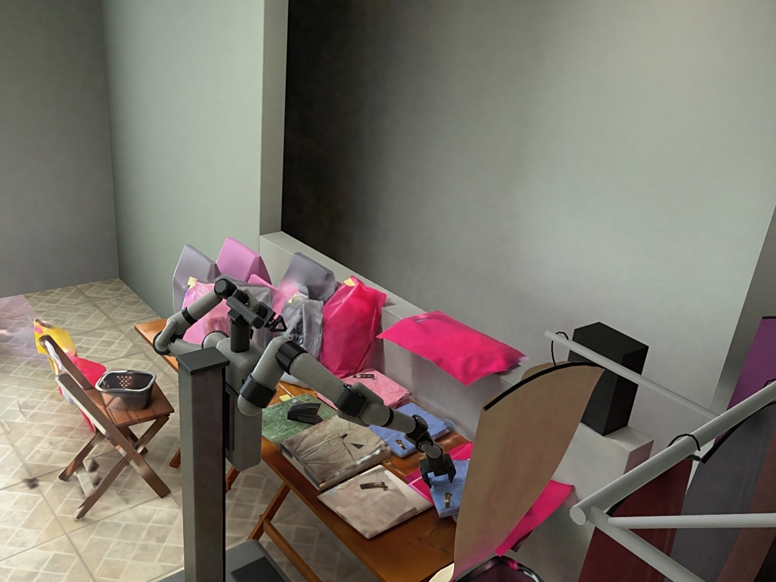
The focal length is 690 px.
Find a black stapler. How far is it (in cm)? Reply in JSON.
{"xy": [307, 416], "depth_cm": 256.0}
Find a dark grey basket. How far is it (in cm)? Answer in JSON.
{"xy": [120, 385], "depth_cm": 319.7}
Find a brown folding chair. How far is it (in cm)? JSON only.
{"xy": [79, 383], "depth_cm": 316.8}
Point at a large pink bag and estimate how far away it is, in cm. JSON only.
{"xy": [465, 347], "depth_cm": 254.1}
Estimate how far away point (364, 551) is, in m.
2.036
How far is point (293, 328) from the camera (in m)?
2.863
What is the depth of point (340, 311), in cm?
283.1
